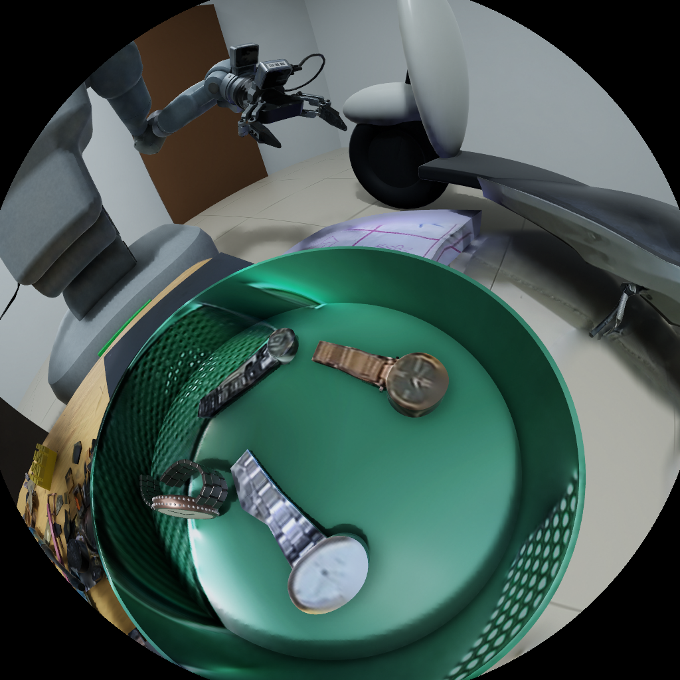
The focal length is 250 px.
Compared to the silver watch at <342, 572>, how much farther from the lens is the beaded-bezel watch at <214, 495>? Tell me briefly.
2.3 cm farther.
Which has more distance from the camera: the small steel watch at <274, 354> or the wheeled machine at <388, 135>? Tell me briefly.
I'd go with the wheeled machine.
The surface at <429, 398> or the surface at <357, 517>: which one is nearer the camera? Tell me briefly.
The closer one is the surface at <357, 517>.
